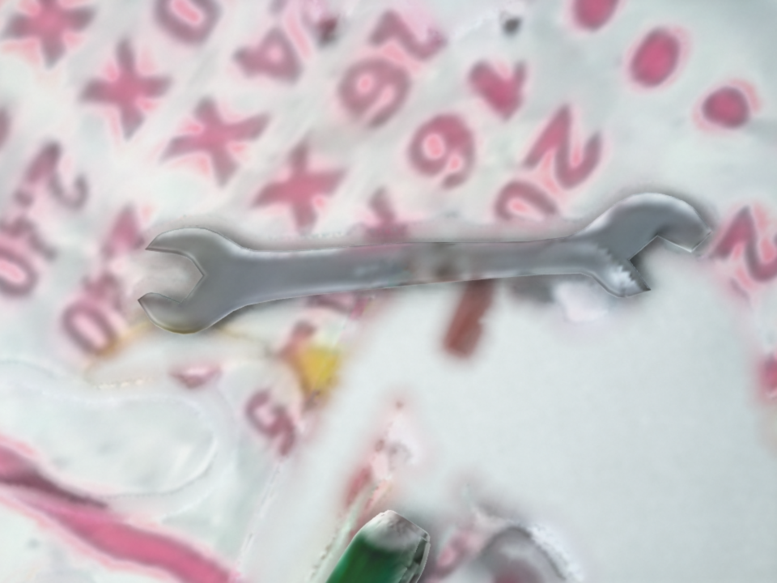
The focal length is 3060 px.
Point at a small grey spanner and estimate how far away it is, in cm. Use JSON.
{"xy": [622, 236], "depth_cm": 68.0}
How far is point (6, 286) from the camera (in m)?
0.689
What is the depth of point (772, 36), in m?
0.690
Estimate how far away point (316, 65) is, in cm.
69.5
